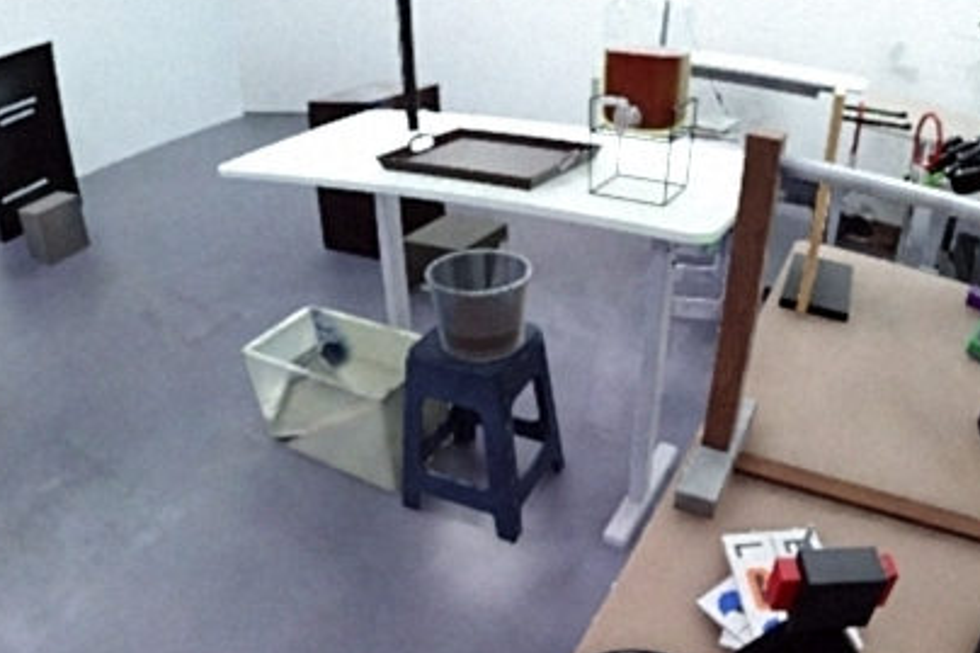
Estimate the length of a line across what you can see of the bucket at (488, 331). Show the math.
Physical size ~ 19.7 cm
Opposite edges: (434, 305), (525, 305)
Apparent size = 525 - 434 = 91 px
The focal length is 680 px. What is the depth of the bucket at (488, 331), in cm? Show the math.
Distance = focal length * physical size / apparent size = 680 * 19.7 / 91 = 147.2 cm
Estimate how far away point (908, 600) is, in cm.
45.3
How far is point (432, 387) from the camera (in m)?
1.522
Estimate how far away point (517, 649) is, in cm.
141.1
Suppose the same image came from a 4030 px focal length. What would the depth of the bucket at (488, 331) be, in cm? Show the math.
Distance = focal length * physical size / apparent size = 4030 * 19.7 / 91 = 872.4 cm
